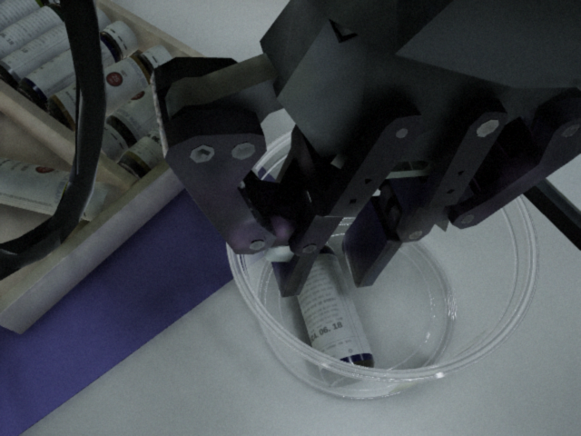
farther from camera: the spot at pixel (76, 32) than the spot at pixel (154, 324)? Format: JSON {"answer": false}
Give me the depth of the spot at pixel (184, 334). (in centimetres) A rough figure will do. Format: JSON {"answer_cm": 24}
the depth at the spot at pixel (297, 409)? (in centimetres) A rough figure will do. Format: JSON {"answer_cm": 22}
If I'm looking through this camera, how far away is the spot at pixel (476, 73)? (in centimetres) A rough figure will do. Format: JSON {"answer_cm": 9}
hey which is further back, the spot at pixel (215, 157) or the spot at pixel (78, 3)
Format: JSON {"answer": "spot at pixel (215, 157)"}
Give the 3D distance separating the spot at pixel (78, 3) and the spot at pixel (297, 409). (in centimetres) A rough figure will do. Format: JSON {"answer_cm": 20}
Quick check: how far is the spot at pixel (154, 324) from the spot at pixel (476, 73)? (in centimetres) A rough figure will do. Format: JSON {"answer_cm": 20}
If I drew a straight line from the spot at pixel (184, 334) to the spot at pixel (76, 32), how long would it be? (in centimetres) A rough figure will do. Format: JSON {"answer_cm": 19}
